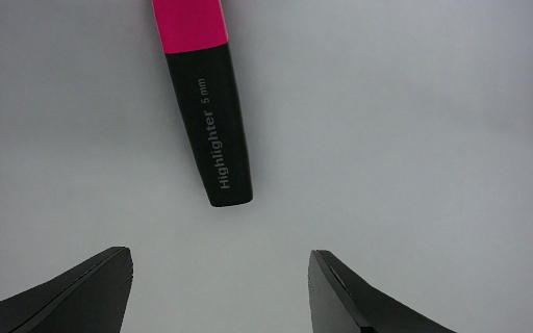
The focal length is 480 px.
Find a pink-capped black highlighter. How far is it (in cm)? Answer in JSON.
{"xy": [198, 91], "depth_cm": 18.6}
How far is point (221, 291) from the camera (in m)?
0.261
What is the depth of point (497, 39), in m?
0.192
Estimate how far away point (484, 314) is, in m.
0.268
